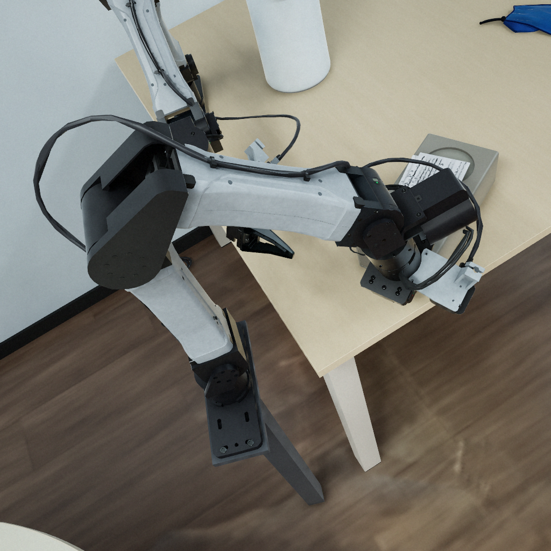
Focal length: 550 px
nearer of the white electric kettle at (280, 30) and the spot at (371, 16): The white electric kettle at (280, 30).
depth of the blue cloth at (518, 22): 1.09 m.
the spot at (135, 372) depth from viewpoint: 1.75 m.
depth at the spot at (220, 39): 1.32 m.
